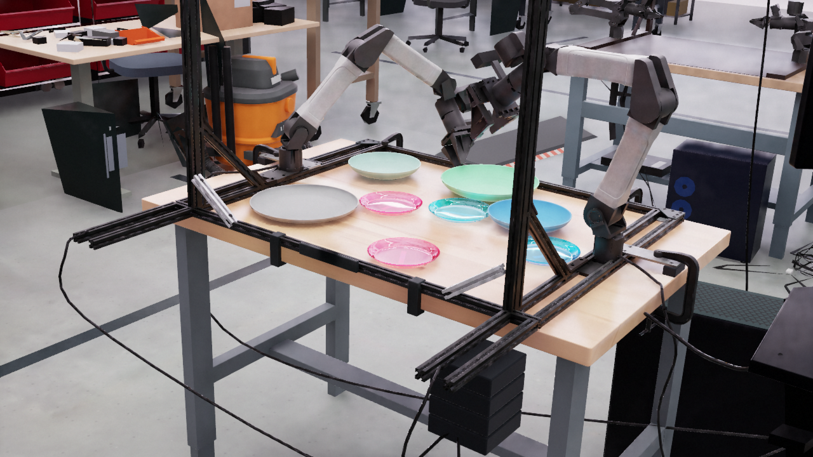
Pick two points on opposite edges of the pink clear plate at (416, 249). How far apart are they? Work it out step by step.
Actual size ≈ 15.6 cm
Edge pixels: (367, 252), (440, 252)
Apparent size = 440 - 367 = 73 px
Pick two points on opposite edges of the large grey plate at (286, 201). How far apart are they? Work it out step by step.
Actual size ≈ 26.4 cm
Edge pixels: (249, 203), (358, 203)
Apparent size = 358 - 249 = 109 px
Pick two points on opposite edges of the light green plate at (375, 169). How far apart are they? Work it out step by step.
Actual size ≈ 19.2 cm
Edge pixels: (350, 165), (420, 165)
Apparent size = 420 - 350 = 70 px
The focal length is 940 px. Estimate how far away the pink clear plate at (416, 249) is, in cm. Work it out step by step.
Distance = focal length · actual size / apparent size = 940 · 15.6 / 73 = 200.9 cm
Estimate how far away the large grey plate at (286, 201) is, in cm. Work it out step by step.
Distance = focal length · actual size / apparent size = 940 · 26.4 / 109 = 227.7 cm
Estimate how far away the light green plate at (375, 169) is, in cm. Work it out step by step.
Distance = focal length · actual size / apparent size = 940 · 19.2 / 70 = 257.8 cm
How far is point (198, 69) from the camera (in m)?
2.13
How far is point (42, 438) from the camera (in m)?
2.81
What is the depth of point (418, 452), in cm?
279.0
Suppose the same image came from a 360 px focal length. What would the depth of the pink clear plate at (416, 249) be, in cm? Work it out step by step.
Distance = focal length · actual size / apparent size = 360 · 15.6 / 73 = 76.9 cm
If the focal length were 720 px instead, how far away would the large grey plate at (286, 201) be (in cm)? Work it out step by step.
Distance = focal length · actual size / apparent size = 720 · 26.4 / 109 = 174.4 cm
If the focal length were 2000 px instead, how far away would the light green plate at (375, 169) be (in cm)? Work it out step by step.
Distance = focal length · actual size / apparent size = 2000 · 19.2 / 70 = 548.6 cm
